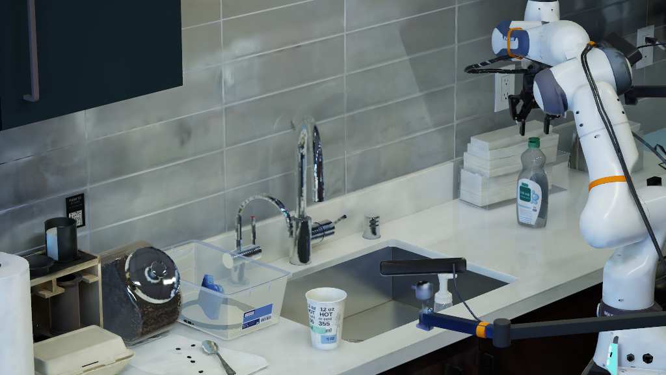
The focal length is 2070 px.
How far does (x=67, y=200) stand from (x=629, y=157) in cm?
120.6

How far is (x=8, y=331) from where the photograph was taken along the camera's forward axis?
395.1cm

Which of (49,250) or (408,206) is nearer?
(49,250)

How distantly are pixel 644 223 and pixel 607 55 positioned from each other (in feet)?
1.312

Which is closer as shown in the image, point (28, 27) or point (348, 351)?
point (28, 27)

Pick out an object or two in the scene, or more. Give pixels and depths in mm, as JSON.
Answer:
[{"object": "clear plastic bin", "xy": [226, 314], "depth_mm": 4424}, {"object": "bottle", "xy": [532, 184], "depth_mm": 5114}, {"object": "clear holder", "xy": [500, 189], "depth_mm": 5285}, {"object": "metal spoon", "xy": [209, 346], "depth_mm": 4405}]

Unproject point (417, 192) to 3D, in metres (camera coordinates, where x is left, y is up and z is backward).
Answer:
(-0.216, -0.012, -5.259)

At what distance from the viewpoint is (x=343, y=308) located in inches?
172.99

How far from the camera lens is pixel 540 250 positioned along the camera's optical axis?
16.387 ft

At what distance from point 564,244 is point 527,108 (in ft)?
1.127

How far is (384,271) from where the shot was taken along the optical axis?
4.087m

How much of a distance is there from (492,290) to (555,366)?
0.284 m

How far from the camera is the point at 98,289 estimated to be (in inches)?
173.18

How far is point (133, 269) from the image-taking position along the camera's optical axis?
4.376 m

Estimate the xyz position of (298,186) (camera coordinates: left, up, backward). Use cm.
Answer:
(8.0, 0.2, -486.0)

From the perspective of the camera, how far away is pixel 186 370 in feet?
14.100

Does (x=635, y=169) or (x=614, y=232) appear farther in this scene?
(x=635, y=169)

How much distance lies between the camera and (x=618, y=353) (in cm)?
446.0
